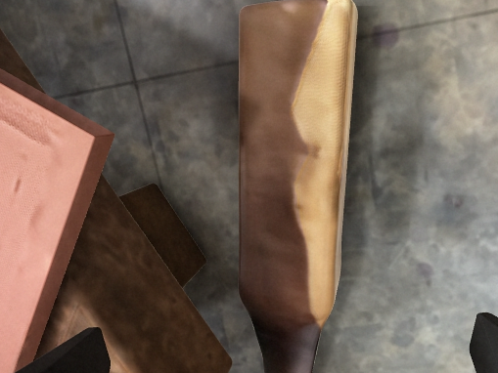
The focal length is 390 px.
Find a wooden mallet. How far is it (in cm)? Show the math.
Location: (296, 185)
Opposite edges: (238, 213), (343, 213)
Size in pixels = 343 - 238 = 105 px
True size ≈ 6.5 cm
Depth = focal length × true size / size in pixels = 390 × 6.5 / 105 = 24.1 cm
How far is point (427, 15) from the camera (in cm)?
24.5
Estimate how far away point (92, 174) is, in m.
0.142
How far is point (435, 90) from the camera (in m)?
0.255
